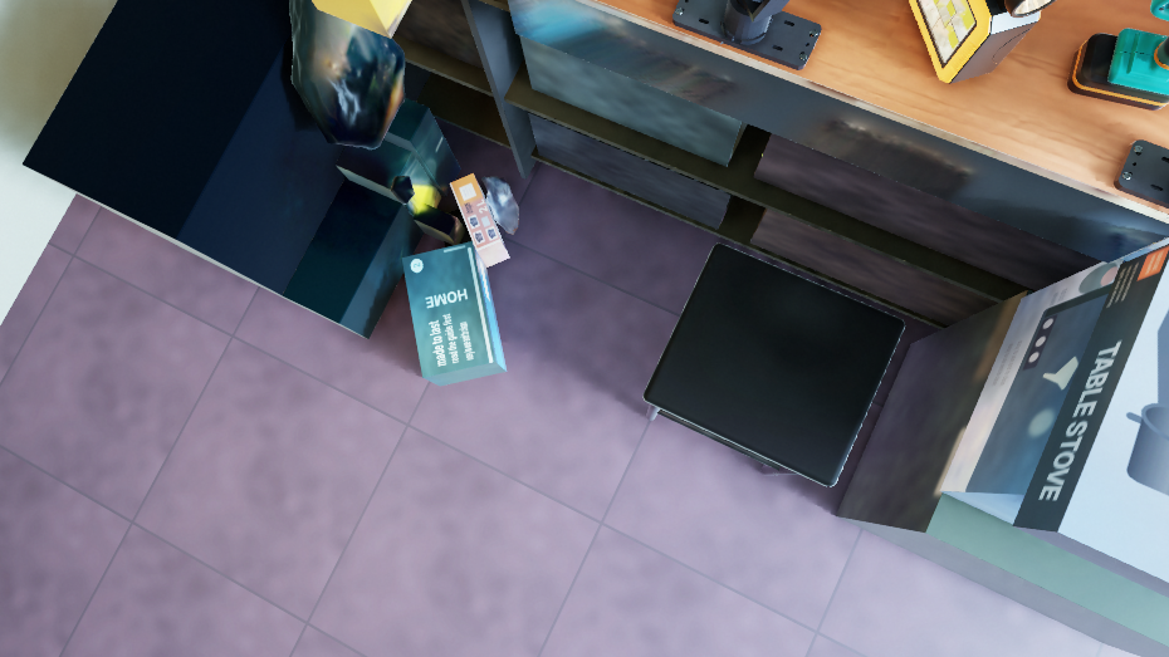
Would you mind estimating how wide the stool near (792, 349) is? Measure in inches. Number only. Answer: 15.2
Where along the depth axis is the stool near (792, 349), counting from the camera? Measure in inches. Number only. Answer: 53.7
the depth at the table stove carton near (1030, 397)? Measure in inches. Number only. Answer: 44.9
